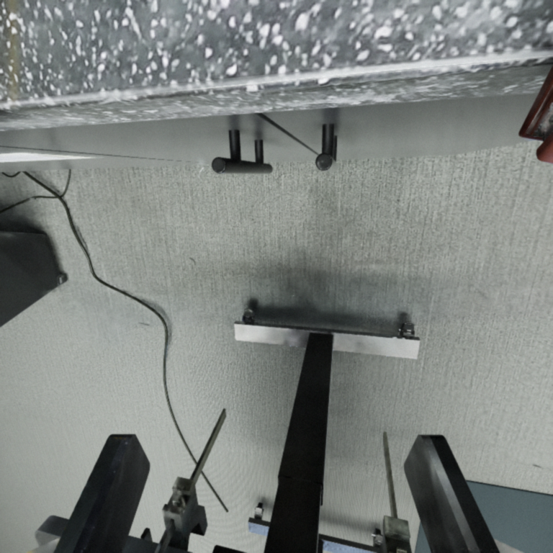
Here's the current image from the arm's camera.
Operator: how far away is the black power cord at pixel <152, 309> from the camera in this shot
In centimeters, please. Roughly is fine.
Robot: 118 cm
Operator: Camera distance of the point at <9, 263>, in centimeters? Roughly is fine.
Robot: 106 cm
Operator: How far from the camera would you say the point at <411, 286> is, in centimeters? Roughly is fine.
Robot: 95 cm
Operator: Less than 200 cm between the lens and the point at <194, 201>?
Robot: yep
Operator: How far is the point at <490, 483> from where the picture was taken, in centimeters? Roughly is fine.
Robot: 112 cm
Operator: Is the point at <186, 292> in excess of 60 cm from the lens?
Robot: yep
